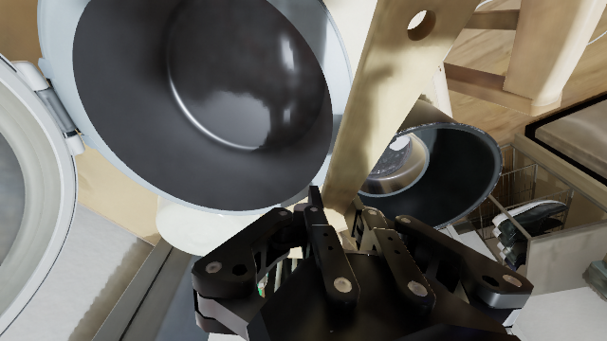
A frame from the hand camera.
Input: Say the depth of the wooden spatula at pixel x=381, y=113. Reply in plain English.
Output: The wooden spatula at pixel x=381, y=113 is at a depth of 3.4 inches.
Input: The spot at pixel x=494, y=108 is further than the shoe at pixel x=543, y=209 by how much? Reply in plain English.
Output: With the shoe at pixel x=543, y=209 set to zero depth, the spot at pixel x=494, y=108 sits at 6.6 inches.
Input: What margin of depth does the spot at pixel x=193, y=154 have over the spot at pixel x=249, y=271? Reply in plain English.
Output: Taking the spot at pixel x=249, y=271 as the reference, the spot at pixel x=193, y=154 is farther away by 9.3 inches.
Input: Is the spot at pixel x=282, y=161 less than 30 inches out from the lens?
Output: Yes.
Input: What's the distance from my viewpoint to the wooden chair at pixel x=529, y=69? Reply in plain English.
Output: The distance from the camera to the wooden chair at pixel x=529, y=69 is 11.6 inches.
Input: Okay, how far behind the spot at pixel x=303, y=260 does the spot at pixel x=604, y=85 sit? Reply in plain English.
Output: The extra depth of the spot at pixel x=604, y=85 over the spot at pixel x=303, y=260 is 40.8 inches.
